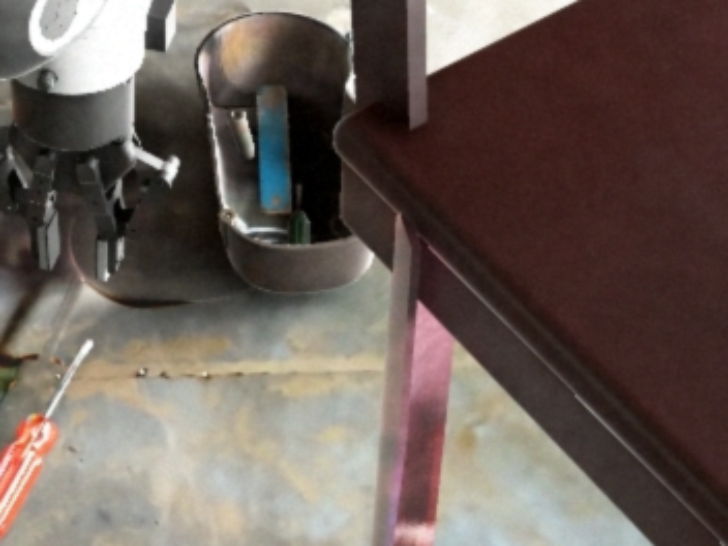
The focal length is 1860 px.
Question: Guess how far the point at x=40, y=249 is from the lens. (in cm)
Answer: 123 cm

Question: Which sits further from the lens, the long orange screwdriver @ x=1, y=501 or the point at x=187, y=170?
Answer: the point at x=187, y=170

Question: The point at x=669, y=447 nearer to the lens than the point at x=468, y=81? Write 1 for yes and 0 for no.
Answer: 1

Question: I'd like the distance from the camera to the point at x=451, y=278. (in cm)
Answer: 83 cm

Question: Give me the depth of the point at x=286, y=340. (in cm)
Answer: 132 cm

